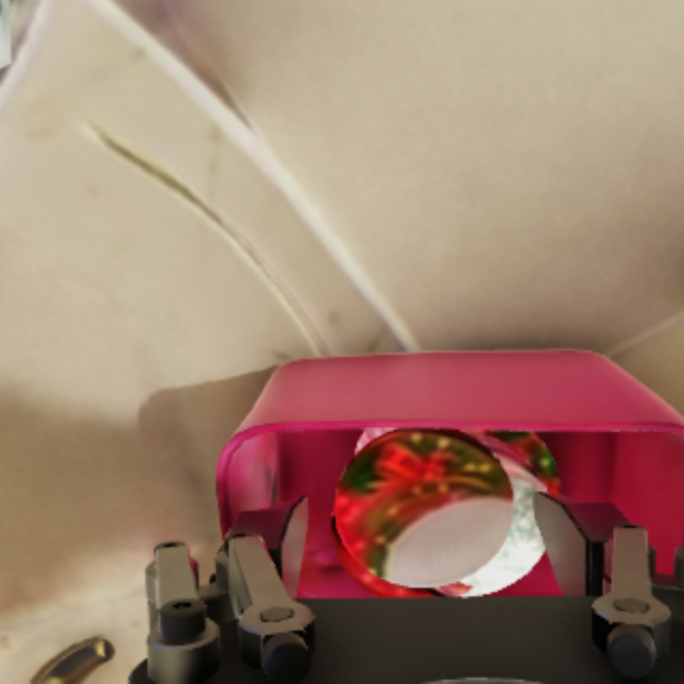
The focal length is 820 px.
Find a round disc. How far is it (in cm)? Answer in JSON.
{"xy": [405, 518], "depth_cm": 24.2}
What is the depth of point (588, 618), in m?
0.132
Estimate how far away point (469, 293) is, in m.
0.254
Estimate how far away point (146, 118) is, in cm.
23.6
